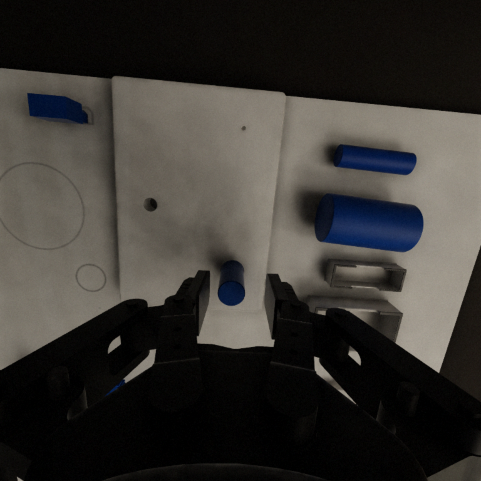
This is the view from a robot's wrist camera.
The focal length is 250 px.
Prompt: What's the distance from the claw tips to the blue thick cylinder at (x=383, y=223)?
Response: Estimated at 0.099 meters.

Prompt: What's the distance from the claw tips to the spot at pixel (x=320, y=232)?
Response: Estimated at 0.070 meters.

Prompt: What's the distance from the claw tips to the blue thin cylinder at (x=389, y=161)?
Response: Estimated at 0.129 meters.

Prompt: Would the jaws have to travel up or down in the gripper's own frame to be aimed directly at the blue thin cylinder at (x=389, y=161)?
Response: You'd move up.

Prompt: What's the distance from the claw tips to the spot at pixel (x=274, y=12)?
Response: Estimated at 0.178 meters.

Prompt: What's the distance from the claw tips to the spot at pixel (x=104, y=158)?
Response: Estimated at 0.129 meters.

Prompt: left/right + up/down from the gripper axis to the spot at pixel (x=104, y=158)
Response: It's 0.093 meters left and 0.079 meters up.

